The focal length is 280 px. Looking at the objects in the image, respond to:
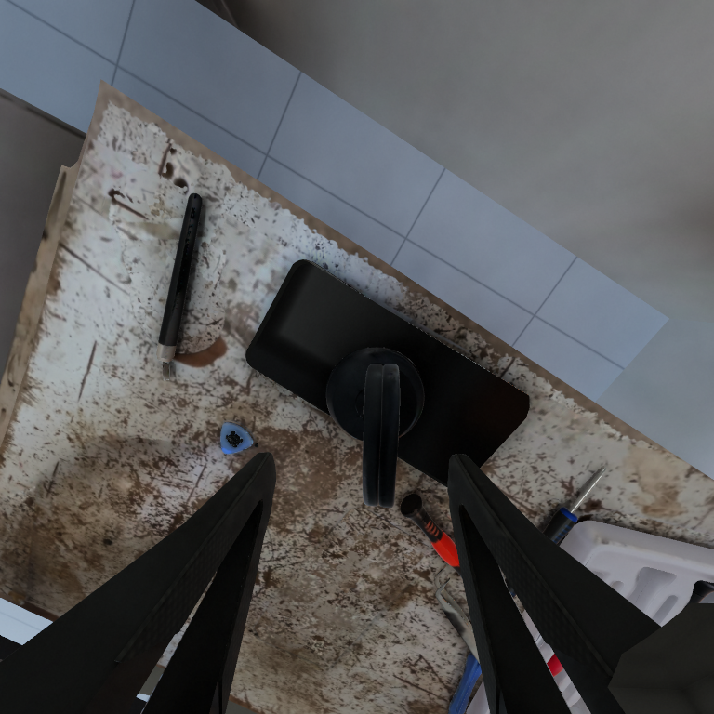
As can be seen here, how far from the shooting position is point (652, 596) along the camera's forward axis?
0.175 m

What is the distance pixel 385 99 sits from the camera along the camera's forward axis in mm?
632

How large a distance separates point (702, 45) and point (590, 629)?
1.749ft

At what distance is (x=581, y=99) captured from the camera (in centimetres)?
39.3

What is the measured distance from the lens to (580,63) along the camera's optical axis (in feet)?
1.164

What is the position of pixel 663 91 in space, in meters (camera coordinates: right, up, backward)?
(0.369, 0.320, -0.333)

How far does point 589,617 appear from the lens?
45 millimetres

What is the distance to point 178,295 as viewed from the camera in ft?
0.515

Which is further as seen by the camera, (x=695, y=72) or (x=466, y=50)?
(x=466, y=50)

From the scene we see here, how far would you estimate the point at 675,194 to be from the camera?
1.462ft

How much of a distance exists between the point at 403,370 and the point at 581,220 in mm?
764

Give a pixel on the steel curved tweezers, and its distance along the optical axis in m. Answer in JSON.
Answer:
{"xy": [467, 630], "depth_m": 0.208}

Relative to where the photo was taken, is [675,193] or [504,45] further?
[675,193]

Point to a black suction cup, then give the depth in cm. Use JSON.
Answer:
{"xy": [371, 411], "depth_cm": 9.7}

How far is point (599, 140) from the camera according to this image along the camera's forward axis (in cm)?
43.5

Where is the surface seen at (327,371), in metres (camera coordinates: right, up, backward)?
(-0.017, -0.008, -0.159)

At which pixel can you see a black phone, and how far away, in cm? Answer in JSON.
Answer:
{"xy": [310, 337], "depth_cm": 15.5}

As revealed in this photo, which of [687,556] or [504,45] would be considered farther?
[504,45]

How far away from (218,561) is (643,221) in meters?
0.811

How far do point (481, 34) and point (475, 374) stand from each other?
0.533m

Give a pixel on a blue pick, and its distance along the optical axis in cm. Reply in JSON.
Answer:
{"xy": [241, 431], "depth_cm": 18.5}
